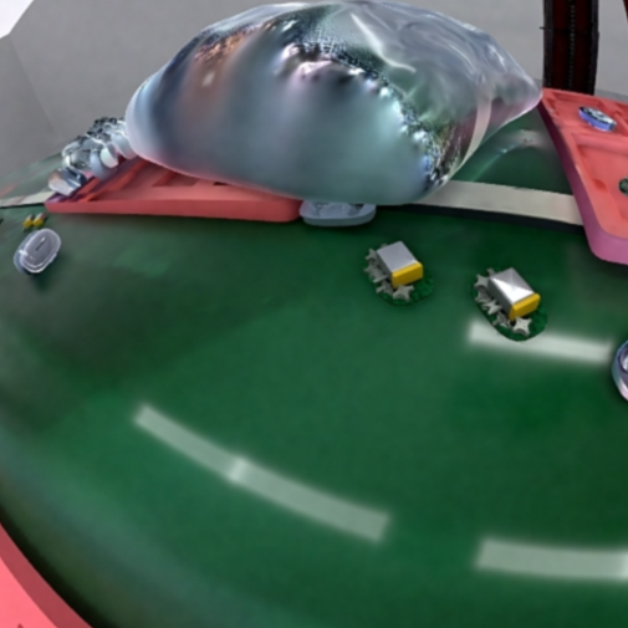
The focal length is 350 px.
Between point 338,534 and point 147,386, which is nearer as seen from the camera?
point 338,534

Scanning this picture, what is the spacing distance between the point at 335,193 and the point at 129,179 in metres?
0.35

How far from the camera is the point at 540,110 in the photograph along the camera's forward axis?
1.044 ft

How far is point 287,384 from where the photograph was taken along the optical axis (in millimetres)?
184

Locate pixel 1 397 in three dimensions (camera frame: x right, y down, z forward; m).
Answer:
(-0.286, 0.085, 0.228)

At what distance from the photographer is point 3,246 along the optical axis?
0.47 metres

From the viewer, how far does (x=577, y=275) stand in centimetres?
17.7

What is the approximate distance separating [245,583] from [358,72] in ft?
0.87

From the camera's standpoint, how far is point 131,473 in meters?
0.17

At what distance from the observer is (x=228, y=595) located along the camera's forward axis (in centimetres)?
12.0

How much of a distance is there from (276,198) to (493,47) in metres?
0.24

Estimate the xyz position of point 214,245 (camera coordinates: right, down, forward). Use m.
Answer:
(-0.083, -0.056, 0.279)

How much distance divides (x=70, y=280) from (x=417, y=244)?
342 mm

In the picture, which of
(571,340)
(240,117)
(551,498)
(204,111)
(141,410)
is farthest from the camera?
(204,111)

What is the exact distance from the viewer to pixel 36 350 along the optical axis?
10.03 inches

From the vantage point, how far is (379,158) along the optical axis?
0.18m

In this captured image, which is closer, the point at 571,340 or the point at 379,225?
the point at 571,340
